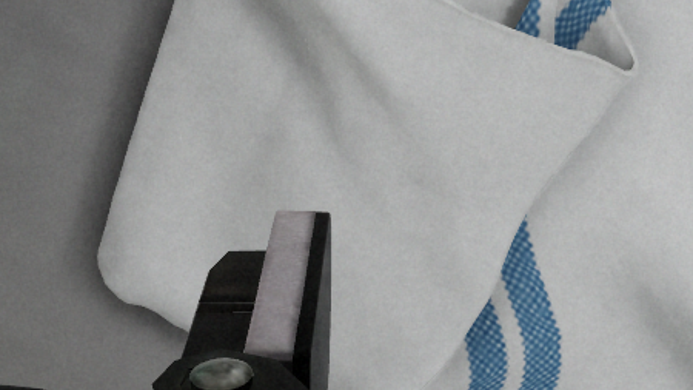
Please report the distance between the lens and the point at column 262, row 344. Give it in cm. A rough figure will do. 12 cm
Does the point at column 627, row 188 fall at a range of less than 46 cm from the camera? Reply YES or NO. YES
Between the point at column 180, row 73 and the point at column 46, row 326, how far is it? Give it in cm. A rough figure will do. 9 cm
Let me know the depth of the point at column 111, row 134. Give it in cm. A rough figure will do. 34 cm
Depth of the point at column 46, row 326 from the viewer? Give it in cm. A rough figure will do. 36 cm
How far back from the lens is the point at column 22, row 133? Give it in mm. 340 mm
